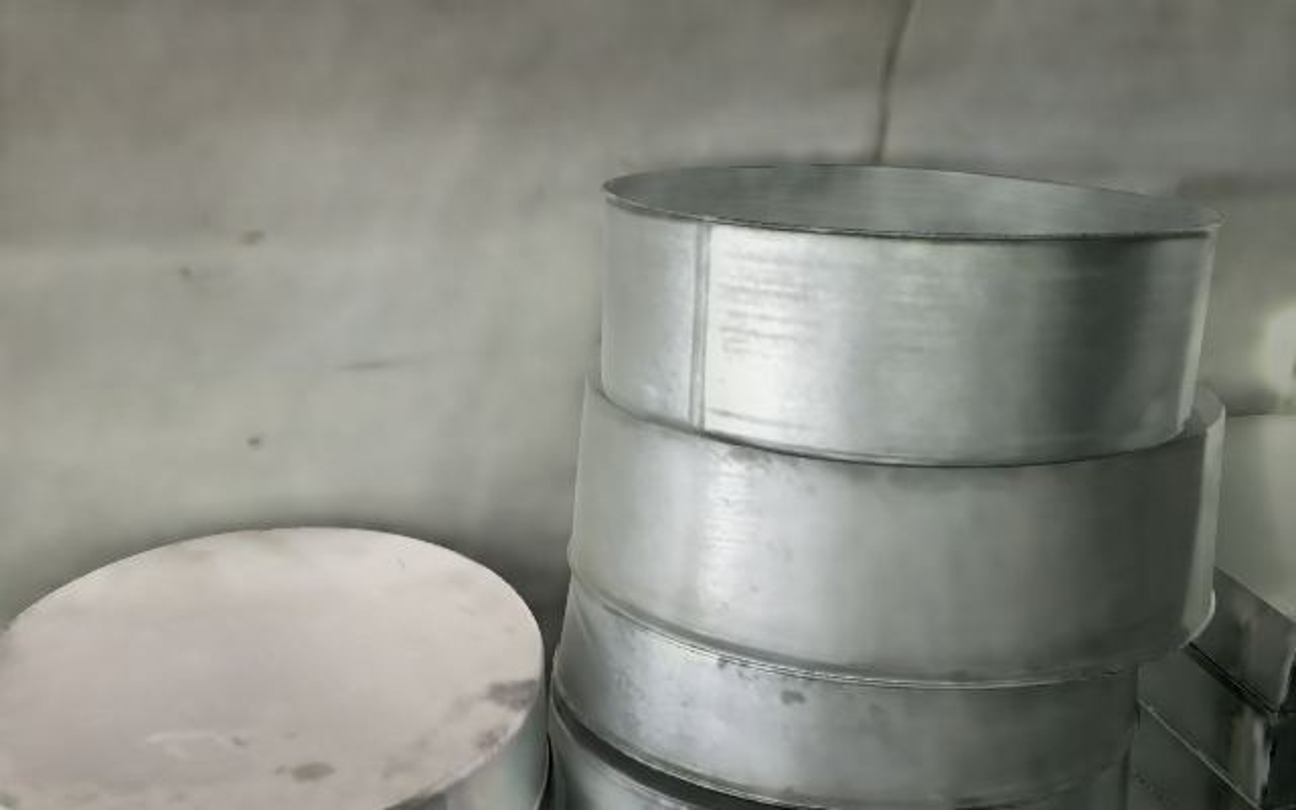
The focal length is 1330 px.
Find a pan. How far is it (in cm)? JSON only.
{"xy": [873, 272], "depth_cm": 44.5}
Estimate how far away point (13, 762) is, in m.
0.488
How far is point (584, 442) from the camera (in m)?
0.586
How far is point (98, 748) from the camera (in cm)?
49.7
